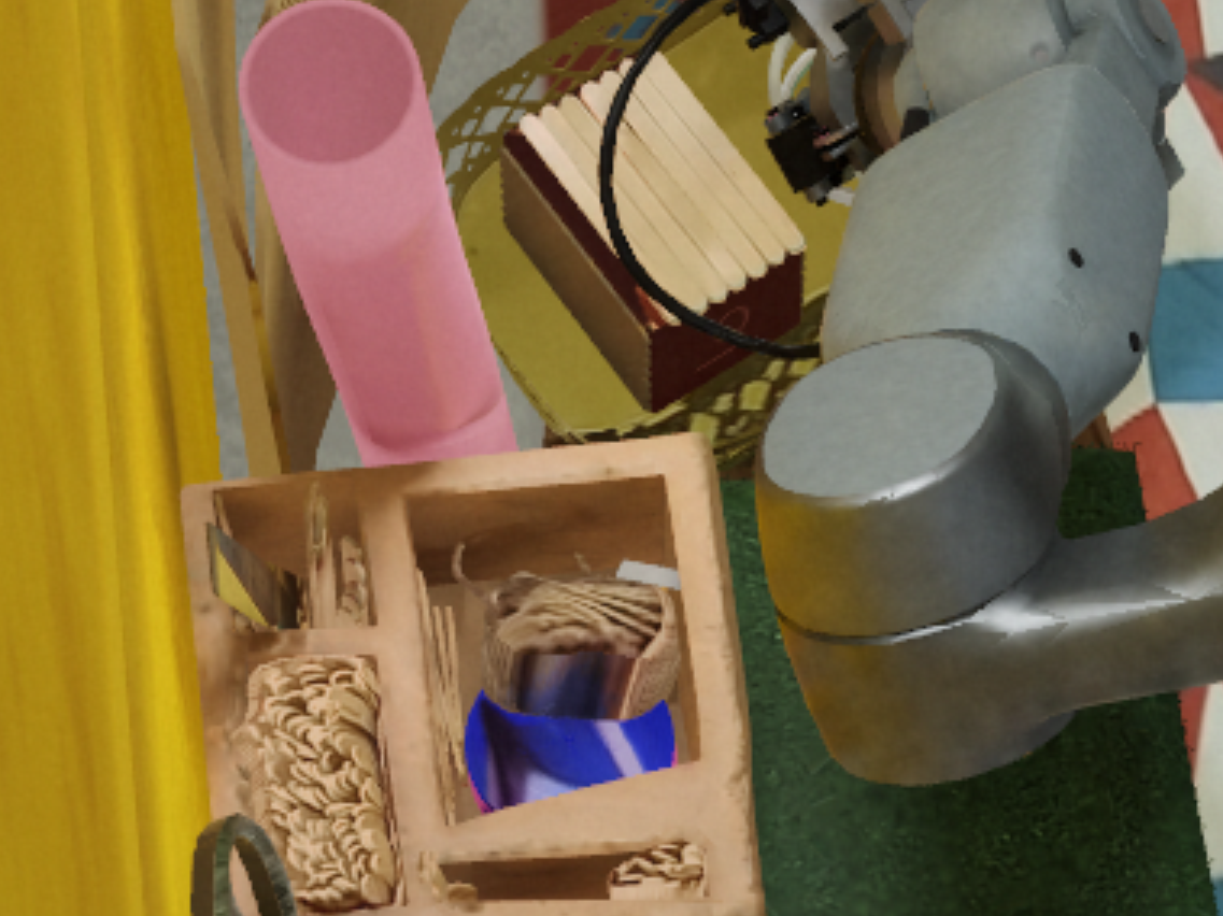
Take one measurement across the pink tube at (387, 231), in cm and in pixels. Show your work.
Physical size ≈ 5.9 cm
Edges: (287, 258), (451, 215)
Size in the image = √((451 - 287)² + (258 - 215)²) = 170 px
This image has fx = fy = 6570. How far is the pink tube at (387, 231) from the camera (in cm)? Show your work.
Distance from the camera = focal length × physical size / size in the image = 6570 × 5.9 / 170 = 228.0 cm
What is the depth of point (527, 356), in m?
2.648
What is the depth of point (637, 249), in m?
2.586
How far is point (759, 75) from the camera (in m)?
2.709
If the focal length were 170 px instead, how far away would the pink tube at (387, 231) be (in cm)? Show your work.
Distance from the camera = focal length × physical size / size in the image = 170 × 5.9 / 170 = 5.9 cm
